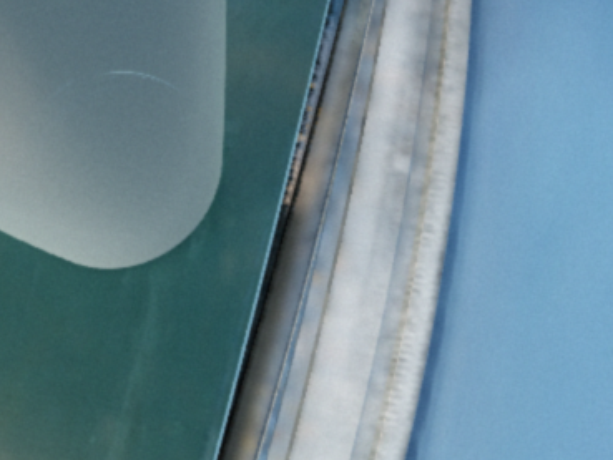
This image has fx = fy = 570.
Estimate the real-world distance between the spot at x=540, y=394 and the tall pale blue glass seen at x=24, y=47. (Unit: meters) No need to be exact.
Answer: 0.13
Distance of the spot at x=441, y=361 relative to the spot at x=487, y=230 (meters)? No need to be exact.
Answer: 0.05
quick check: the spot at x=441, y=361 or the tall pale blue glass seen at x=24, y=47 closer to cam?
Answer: tall pale blue glass seen at x=24, y=47
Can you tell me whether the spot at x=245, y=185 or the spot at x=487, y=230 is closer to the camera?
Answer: spot at x=245, y=185
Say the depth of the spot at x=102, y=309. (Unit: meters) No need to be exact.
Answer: 0.15
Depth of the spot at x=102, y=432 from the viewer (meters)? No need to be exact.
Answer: 0.14
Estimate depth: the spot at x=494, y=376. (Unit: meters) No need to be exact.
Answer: 0.16
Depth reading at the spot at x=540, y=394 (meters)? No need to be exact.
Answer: 0.13
